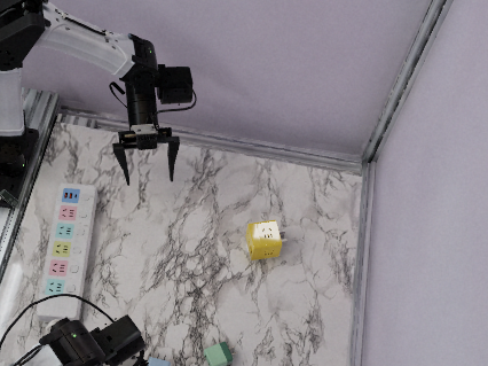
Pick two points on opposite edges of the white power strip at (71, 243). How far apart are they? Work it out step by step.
Real size ~ 8.3 cm
Endpoints: (49, 239), (90, 247)
Size in pixels = sqrt((90 - 49)**2 + (247 - 239)**2) = 42 px
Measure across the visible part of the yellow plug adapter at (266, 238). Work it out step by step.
Real size ~ 7.9 cm
Endpoints: (246, 242), (283, 236)
Size in pixels = sqrt((283 - 246)**2 + (242 - 236)**2) = 37 px
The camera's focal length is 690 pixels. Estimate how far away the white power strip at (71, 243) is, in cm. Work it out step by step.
Depth = focal length * real size / size in pixels = 690 * 8.3 / 42 = 136.4 cm
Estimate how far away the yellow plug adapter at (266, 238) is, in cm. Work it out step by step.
Depth = focal length * real size / size in pixels = 690 * 7.9 / 37 = 147.3 cm
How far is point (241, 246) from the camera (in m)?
1.444
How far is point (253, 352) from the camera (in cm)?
134.3
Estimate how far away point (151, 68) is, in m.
1.243
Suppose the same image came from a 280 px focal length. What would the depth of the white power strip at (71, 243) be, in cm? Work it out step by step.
Depth = focal length * real size / size in pixels = 280 * 8.3 / 42 = 55.3 cm
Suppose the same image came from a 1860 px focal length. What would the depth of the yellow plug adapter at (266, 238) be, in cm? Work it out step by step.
Depth = focal length * real size / size in pixels = 1860 * 7.9 / 37 = 397.1 cm
